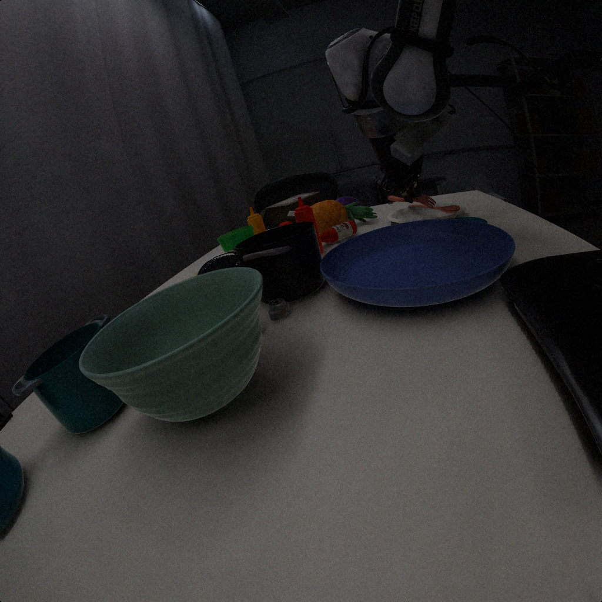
camera-nearest of the small red bottle at (329, 233) and the large blue plate at (447, 250):
the large blue plate
measured depth of the mint green bowl at (201, 331):
29.5 centimetres
the small grey knob at (278, 311) camera depth:
34.4 centimetres
viewer distance to the surface at (485, 251):
33.1 centimetres
